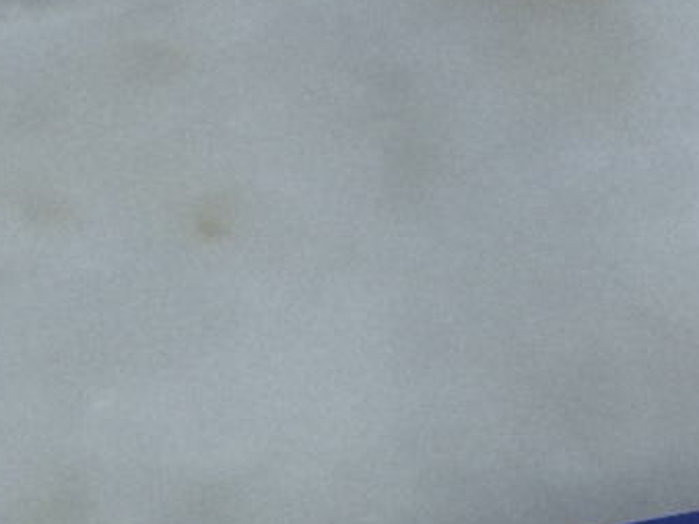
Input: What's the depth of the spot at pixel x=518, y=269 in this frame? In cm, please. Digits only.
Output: 25.5
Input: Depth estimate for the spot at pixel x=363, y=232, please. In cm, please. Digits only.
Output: 25.7
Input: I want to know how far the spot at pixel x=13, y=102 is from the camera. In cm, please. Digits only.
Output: 26.7
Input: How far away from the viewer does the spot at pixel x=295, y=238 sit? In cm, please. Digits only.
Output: 25.6
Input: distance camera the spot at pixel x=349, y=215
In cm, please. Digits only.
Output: 25.9
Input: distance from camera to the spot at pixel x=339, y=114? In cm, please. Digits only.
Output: 26.8
